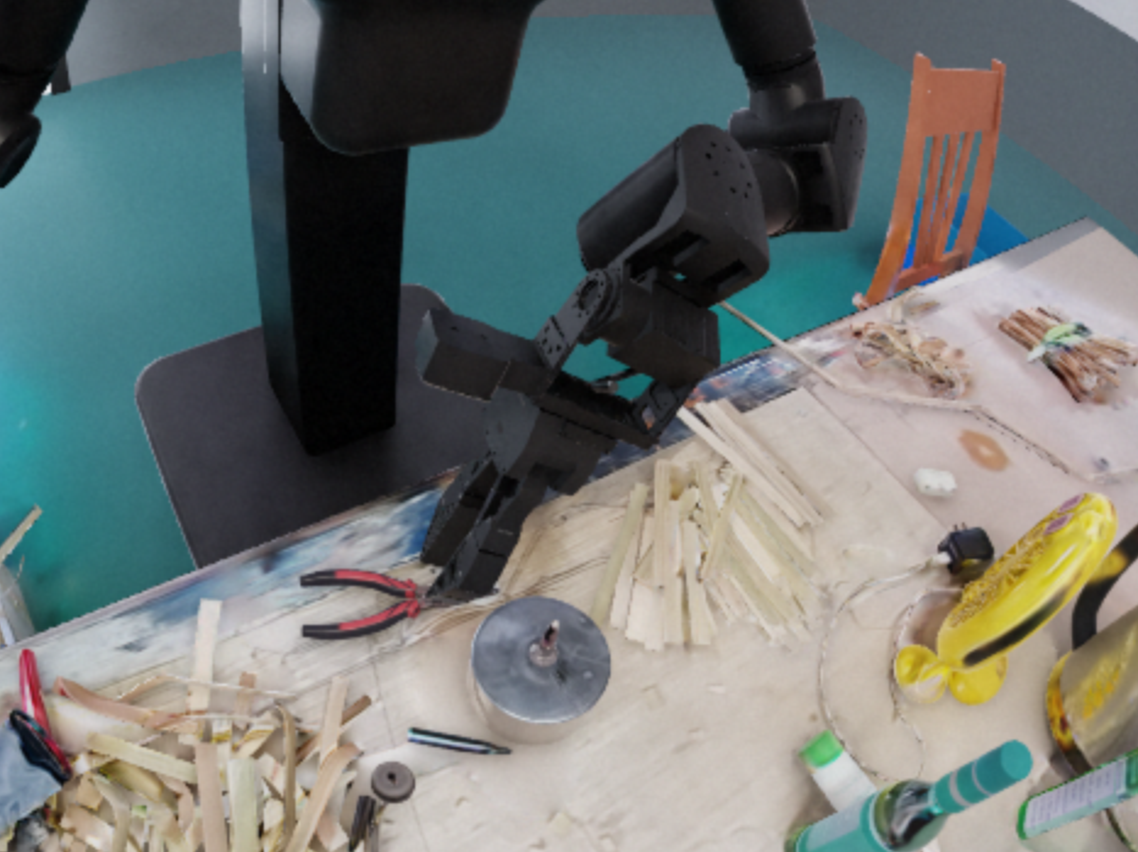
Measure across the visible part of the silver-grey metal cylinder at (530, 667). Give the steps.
Physical size: about 9.8 cm
Endpoints: (476, 632), (593, 707)
Apparent size = sqrt((593 - 476)^2 + (707 - 632)^2) = 139 px
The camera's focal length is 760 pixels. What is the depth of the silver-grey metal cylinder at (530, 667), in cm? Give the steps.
Distance from the camera = focal length * physical size / apparent size = 760 * 9.8 / 139 = 53.6 cm
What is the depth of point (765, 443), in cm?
78.2
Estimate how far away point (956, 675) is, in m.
0.605
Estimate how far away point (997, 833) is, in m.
0.507
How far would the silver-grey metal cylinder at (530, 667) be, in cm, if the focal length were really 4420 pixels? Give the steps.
Distance from the camera = focal length * physical size / apparent size = 4420 * 9.8 / 139 = 311.6 cm
